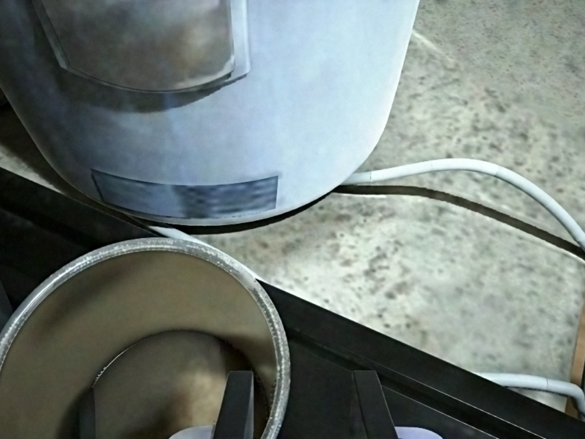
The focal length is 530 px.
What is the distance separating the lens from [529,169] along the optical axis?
39.3 centimetres

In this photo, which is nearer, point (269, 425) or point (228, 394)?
point (228, 394)

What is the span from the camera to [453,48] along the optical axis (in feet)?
1.51

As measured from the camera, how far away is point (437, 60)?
453 millimetres

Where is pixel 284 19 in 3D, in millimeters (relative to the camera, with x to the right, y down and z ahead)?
(-3, -80, 213)

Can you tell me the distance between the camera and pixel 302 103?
259mm

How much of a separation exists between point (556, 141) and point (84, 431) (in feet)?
1.23

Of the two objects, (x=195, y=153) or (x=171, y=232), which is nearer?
(x=195, y=153)

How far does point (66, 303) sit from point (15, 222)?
4.85 inches

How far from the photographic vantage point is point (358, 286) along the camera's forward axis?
0.34 meters

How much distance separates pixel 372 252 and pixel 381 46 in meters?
0.14

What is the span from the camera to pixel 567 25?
1.580 ft

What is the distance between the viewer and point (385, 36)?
0.27 metres

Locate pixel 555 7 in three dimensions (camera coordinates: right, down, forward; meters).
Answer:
(0.243, -0.196, 0.495)

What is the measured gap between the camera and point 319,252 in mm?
352

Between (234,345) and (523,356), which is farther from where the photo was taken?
(523,356)

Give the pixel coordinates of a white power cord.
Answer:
[583,402]

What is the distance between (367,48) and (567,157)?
224 mm
